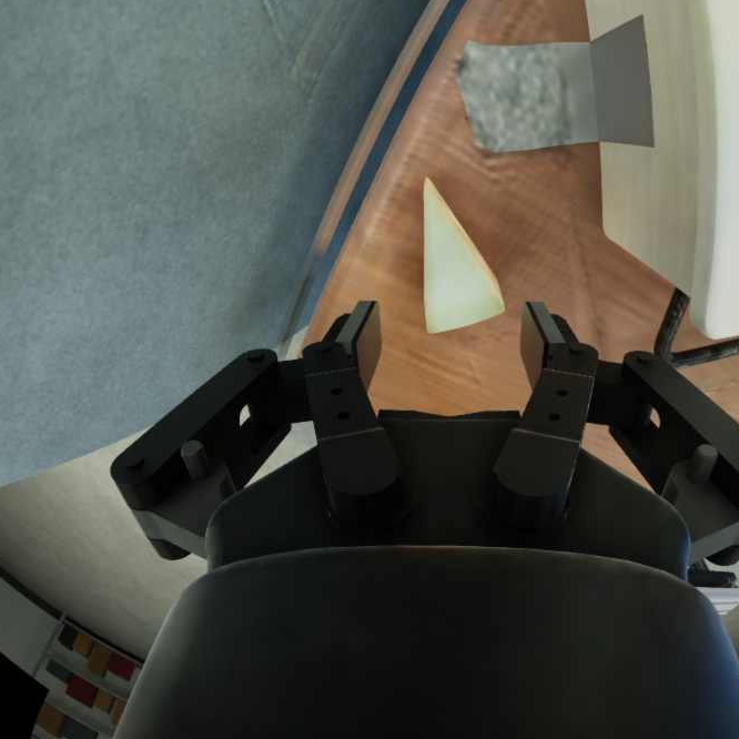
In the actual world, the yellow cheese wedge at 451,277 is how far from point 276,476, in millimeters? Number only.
112
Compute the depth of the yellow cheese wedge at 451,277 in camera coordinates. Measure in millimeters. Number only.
162
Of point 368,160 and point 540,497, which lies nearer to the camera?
point 540,497
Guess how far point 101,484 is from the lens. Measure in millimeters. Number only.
1530
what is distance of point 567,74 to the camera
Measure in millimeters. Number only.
138
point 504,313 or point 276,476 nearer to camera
point 276,476
